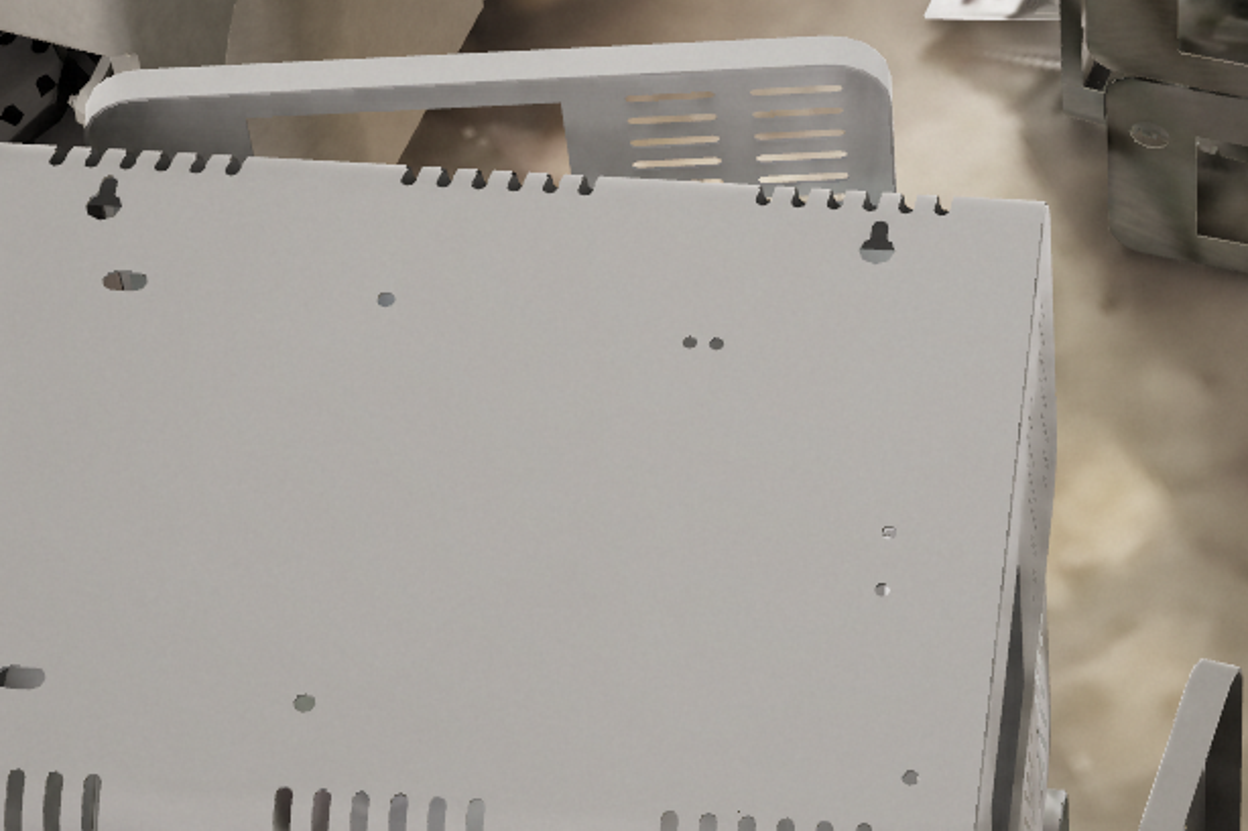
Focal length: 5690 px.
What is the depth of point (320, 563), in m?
1.240
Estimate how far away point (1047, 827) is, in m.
1.451
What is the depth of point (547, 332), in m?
1.278
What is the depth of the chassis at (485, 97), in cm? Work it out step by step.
Physical size ≈ 18.3 cm
Edge pixels: (117, 74), (893, 123)
Size in the image = √((893 - 117)² + (123 - 74)²) = 778 px
Distance = focal length · physical size / size in the image = 5690 · 18.3 / 778 = 133.8 cm
